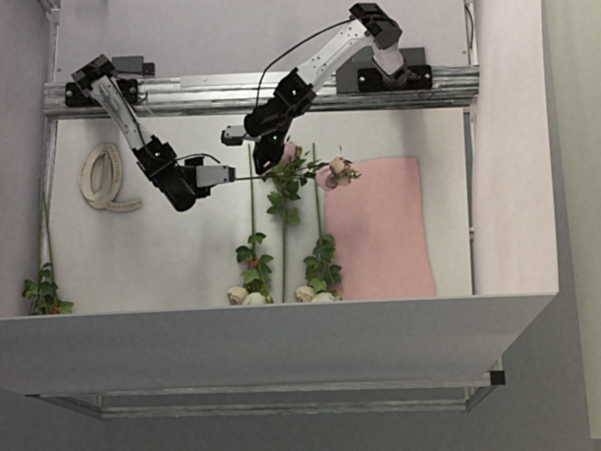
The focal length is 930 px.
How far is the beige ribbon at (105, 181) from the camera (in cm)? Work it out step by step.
Physical span ≈ 11.6 cm
Edges: (82, 192), (122, 174)
Span in the image = √((122 − 82)² + (192 − 174)²) = 44 px
Distance from the camera = focal length × physical span ÷ span in the image = 930 × 11.6 ÷ 44 = 245.2 cm
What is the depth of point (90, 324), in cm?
151.7
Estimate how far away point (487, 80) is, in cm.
228.7
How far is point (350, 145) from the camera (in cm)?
248.7
